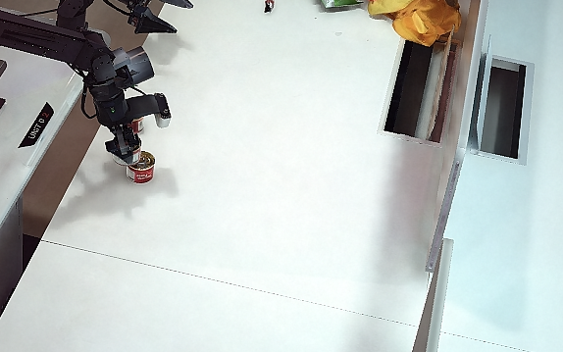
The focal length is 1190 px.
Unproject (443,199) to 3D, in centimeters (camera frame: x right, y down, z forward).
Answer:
(27.8, 4.0, 203.2)

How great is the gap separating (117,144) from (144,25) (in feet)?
1.333

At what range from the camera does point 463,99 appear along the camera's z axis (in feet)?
6.867

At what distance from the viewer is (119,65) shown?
6.926 ft

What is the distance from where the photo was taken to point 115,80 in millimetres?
2118

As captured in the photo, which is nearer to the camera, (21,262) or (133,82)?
(133,82)

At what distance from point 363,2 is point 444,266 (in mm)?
1208

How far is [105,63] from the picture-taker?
2074 mm

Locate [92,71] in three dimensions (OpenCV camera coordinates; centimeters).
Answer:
(-32.8, -18.3, 207.8)

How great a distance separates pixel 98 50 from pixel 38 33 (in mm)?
115

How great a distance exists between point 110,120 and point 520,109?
0.942 meters

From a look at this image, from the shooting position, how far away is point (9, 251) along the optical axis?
276.0 cm

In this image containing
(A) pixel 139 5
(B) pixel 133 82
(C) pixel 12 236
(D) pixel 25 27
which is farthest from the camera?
(C) pixel 12 236

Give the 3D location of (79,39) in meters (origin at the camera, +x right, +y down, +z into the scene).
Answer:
(-0.344, -0.233, 2.042)

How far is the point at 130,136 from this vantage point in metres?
2.171

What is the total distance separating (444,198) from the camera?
6.660ft

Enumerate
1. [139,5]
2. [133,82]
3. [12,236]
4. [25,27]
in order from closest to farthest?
[25,27], [133,82], [139,5], [12,236]

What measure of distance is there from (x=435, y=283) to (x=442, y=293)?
29 mm

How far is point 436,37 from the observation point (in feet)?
9.059

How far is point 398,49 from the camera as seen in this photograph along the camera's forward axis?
2.720 metres

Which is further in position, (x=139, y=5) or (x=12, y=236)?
(x=12, y=236)

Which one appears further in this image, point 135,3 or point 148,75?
point 135,3

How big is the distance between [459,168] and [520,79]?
2.541 feet
